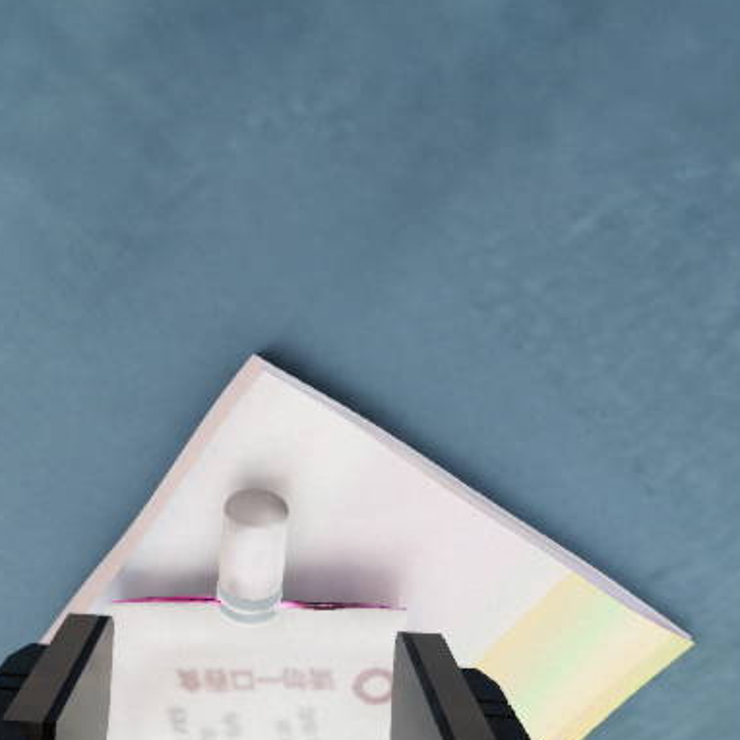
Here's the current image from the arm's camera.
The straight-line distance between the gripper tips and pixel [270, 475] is 94 millimeters.
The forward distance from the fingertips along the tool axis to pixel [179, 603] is 93 millimeters.
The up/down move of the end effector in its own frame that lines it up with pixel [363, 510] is 3 millimeters up.
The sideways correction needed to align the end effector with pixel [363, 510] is 27 millimeters to the right.
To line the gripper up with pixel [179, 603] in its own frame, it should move 21 millimeters to the left and 20 millimeters down.
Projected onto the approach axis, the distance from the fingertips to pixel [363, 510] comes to 98 millimeters.
